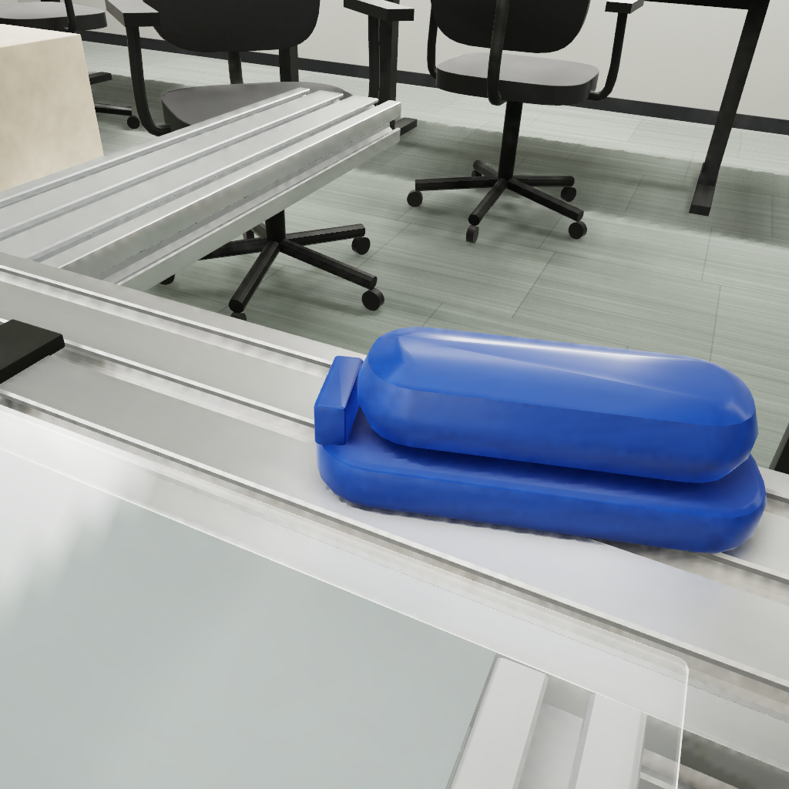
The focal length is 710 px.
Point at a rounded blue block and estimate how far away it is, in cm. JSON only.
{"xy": [538, 461], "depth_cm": 16.2}
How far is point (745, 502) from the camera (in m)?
0.161
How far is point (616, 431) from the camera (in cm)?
15.3
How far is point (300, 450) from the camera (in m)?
0.191
